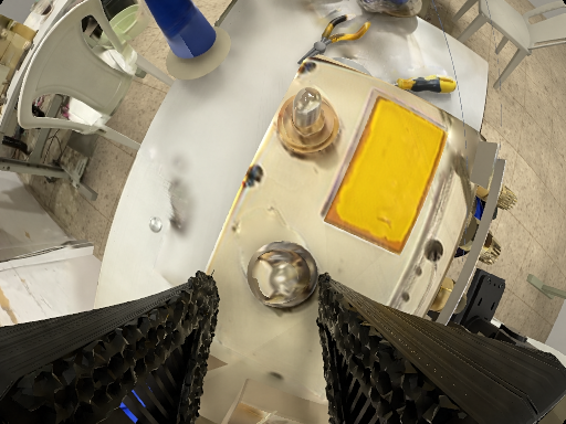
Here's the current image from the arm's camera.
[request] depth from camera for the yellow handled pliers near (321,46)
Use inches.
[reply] 11.9 inches.
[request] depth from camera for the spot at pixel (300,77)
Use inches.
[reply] 3.7 inches.
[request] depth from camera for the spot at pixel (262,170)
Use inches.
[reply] 3.8 inches.
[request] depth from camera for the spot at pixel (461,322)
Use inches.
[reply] 11.5 inches.
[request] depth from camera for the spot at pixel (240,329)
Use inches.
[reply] 3.8 inches.
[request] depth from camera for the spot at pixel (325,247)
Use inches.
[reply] 3.7 inches.
